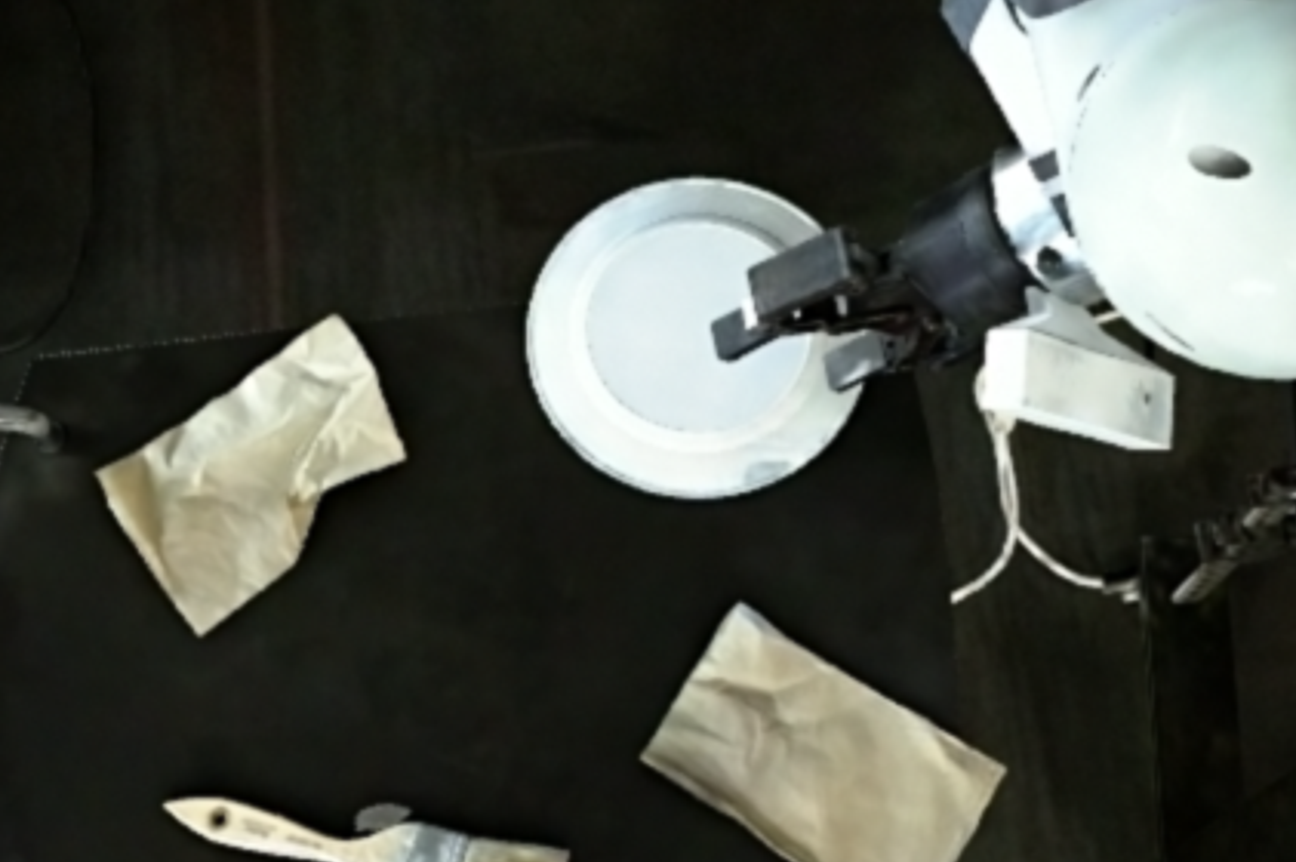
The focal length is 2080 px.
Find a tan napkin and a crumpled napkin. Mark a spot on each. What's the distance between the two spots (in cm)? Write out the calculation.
Tan napkin: at (888, 771), depth ≈ 107.0 cm
Crumpled napkin: at (253, 460), depth ≈ 113.0 cm
Offset in the image plane ≈ 37.1 cm
Depth offset = 113.0 - 107.0 = 6.0 cm
Straight-line distance = sqrt(offset in the image plane^2 + depth offset^2) = sqrt(37.1^2 + 6.0^2) = 37.6 cm
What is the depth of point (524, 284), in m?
1.954
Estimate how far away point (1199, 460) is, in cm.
187.6
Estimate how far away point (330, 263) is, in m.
1.967
